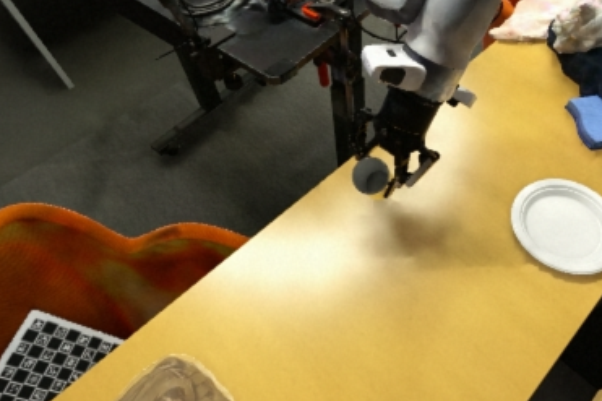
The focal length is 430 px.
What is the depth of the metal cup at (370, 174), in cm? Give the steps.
Actual size ≈ 6.0 cm
Opposite edges: (354, 167), (389, 184)
Apparent size = √((389 − 354)² + (184 − 167)²) = 39 px
Distance = focal length × actual size ÷ apparent size = 430 × 6.0 ÷ 39 = 66.2 cm
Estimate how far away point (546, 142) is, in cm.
81.9
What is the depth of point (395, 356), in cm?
61.1
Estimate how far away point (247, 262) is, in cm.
70.2
